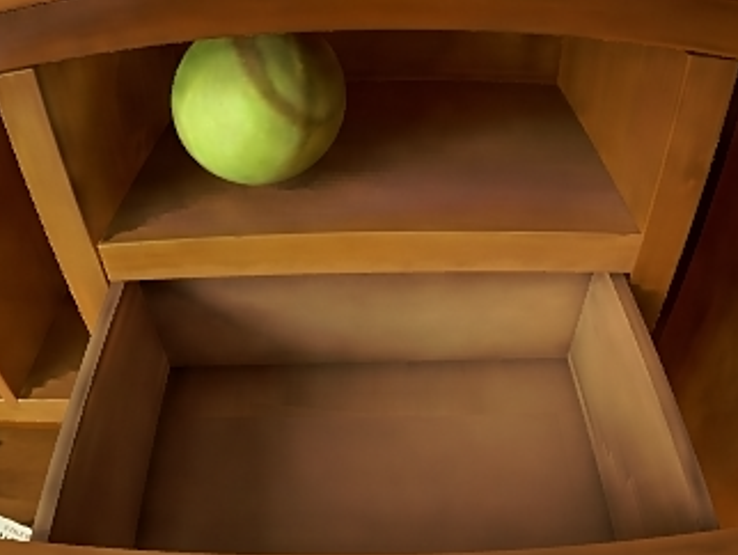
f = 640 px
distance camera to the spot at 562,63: 301 mm
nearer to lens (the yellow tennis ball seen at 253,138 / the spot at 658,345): the yellow tennis ball seen at 253,138
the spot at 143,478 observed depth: 227 mm
